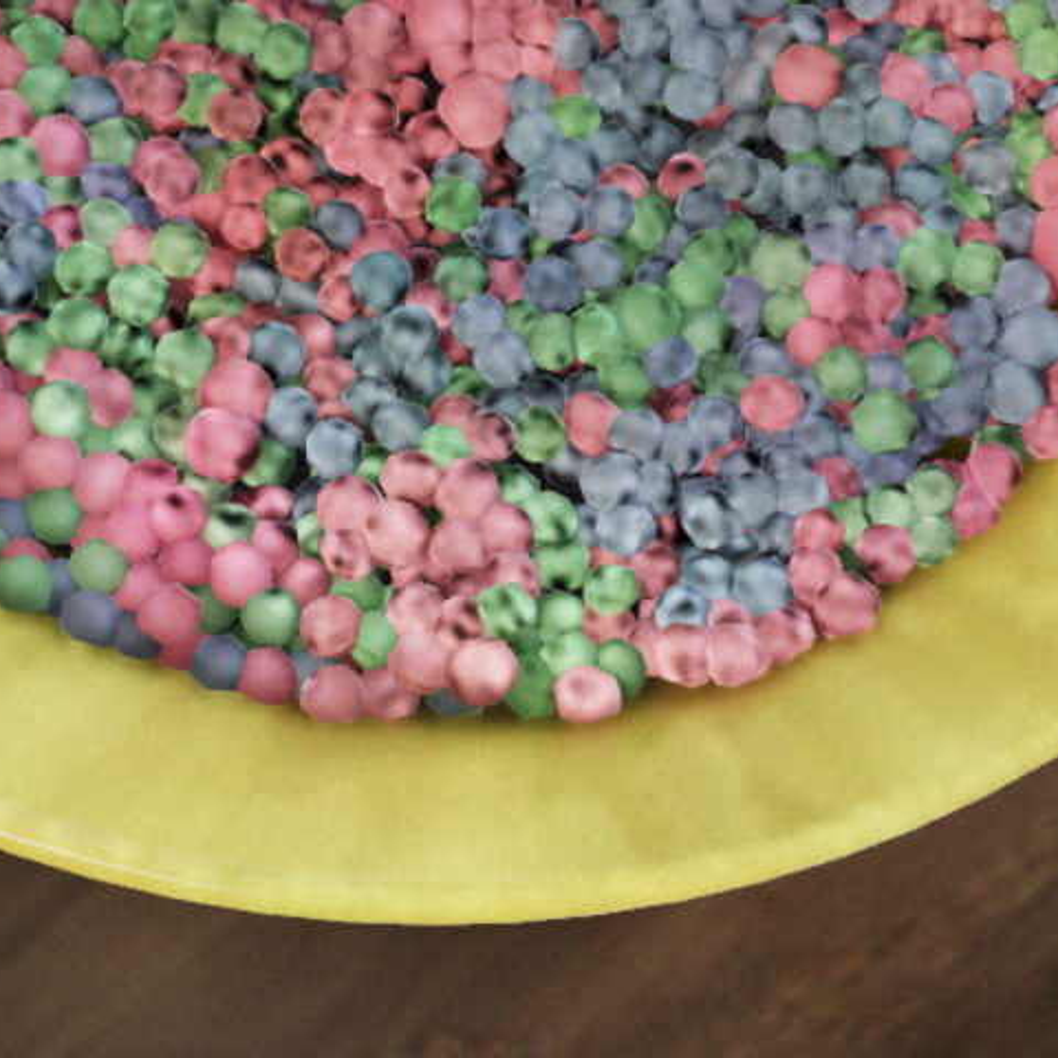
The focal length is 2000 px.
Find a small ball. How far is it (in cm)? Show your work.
Position in the image: (494, 106)
Edge pixels: (387, 206), (521, 72)
Span in pixels = sqrt((521 - 387)**2 + (206 - 72)**2) = 190 px
Real span ~ 1.8 cm
Depth = focal length * real span / span in pixels = 2000 * 1.8 / 190 = 18.9 cm
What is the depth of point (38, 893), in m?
0.197
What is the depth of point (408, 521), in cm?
16.8
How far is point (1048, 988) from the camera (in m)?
0.204
